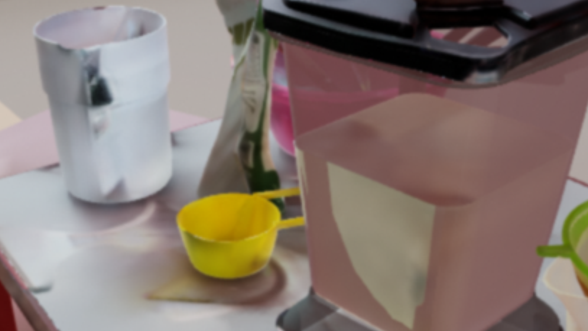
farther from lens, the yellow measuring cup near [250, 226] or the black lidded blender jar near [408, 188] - the yellow measuring cup
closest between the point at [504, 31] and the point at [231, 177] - the point at [504, 31]
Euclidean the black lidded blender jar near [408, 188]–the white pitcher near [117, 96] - 0.360 meters
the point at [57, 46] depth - 0.715 meters
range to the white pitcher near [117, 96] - 0.736 meters
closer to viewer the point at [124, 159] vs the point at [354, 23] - the point at [354, 23]
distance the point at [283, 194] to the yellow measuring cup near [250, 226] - 0.040 meters
